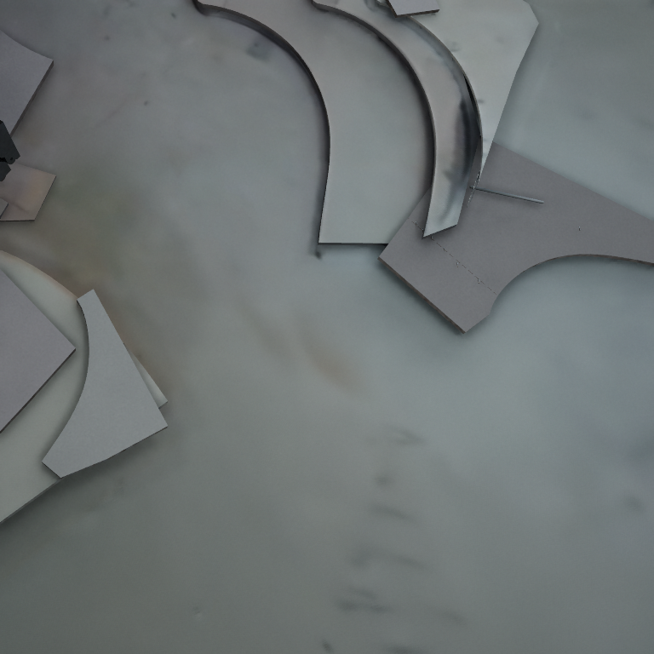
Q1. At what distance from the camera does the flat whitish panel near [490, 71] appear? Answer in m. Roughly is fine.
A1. About 1.3 metres

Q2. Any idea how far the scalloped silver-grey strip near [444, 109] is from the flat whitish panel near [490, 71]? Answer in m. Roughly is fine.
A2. About 0.1 metres

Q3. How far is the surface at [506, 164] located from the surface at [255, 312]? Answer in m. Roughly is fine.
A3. About 0.4 metres

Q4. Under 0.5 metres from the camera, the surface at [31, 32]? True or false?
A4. False

